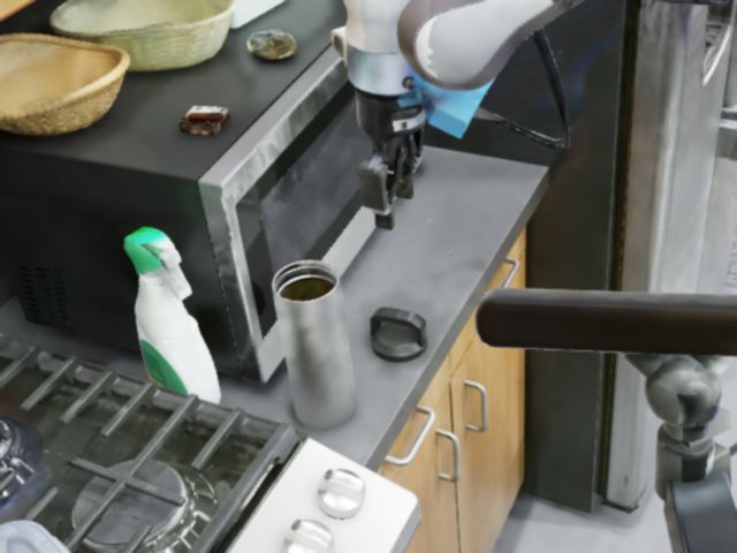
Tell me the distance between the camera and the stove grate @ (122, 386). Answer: 1.13 meters
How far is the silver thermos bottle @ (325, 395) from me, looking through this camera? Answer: 1.13 meters
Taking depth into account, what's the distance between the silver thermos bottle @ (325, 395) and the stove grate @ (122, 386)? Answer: 0.23 meters
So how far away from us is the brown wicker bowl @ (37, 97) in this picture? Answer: 1.21 meters
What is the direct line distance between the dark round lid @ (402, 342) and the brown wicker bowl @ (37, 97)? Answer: 0.54 meters
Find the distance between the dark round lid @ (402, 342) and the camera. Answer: 1.24 meters
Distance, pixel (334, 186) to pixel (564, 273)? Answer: 0.57 meters
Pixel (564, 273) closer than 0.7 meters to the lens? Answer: no
